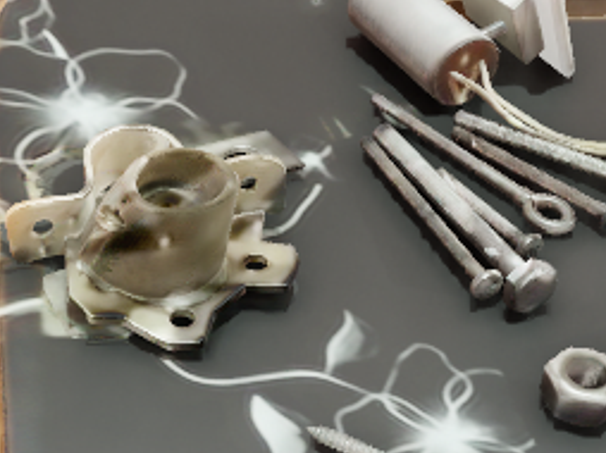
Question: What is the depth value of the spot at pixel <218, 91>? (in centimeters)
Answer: 46.6 cm

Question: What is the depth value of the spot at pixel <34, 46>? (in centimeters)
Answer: 47.3 cm

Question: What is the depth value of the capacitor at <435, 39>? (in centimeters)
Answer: 45.8 cm

